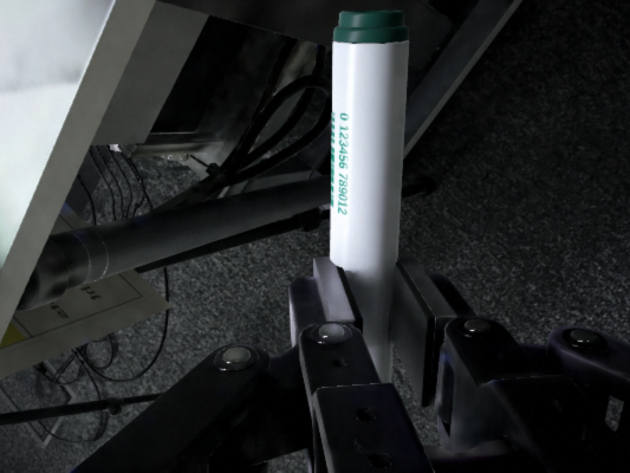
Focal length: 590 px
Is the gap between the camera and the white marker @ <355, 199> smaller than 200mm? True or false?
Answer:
True.
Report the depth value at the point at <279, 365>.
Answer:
113mm.
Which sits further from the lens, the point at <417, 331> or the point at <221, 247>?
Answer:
The point at <221, 247>.
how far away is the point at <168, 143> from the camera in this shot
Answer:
664mm.
